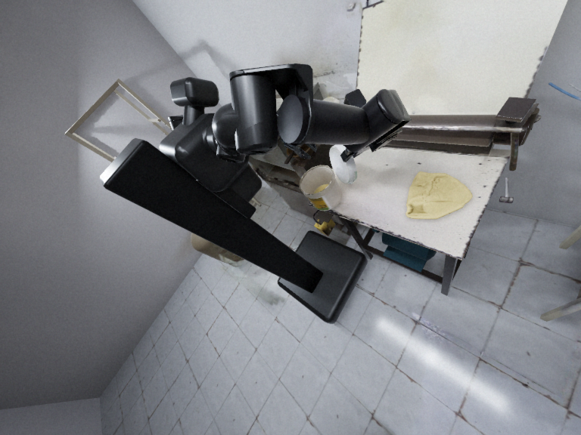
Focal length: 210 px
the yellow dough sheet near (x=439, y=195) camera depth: 73 cm
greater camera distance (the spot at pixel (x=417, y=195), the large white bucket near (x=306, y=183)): the large white bucket near (x=306, y=183)
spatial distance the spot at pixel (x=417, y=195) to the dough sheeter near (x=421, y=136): 22 cm
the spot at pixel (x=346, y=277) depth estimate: 152 cm
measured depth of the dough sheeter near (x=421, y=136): 76 cm
